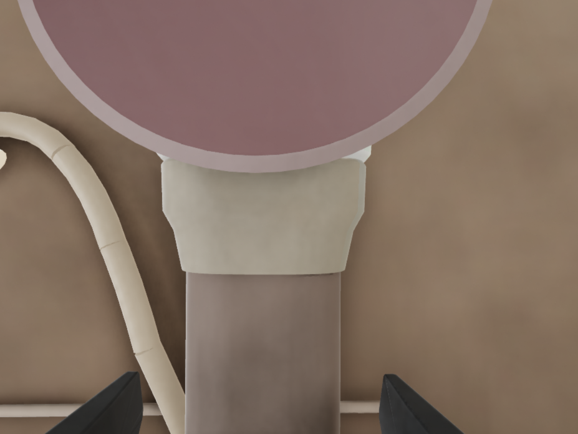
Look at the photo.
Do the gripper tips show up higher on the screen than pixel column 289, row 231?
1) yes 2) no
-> 2)
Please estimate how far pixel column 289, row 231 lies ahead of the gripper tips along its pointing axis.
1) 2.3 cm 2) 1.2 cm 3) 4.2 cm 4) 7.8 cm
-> 1)
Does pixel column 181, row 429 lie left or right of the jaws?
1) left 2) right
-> 1)
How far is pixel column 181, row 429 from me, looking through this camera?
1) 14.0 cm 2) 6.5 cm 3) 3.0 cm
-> 1)
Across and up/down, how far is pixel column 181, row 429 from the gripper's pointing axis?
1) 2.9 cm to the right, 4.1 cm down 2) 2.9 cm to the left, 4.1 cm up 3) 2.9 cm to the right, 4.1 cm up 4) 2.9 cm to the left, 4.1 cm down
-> 4)
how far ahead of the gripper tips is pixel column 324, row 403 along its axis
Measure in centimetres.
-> 0.9 cm
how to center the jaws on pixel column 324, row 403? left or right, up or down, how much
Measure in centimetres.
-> 1.8 cm to the right, 1.4 cm down
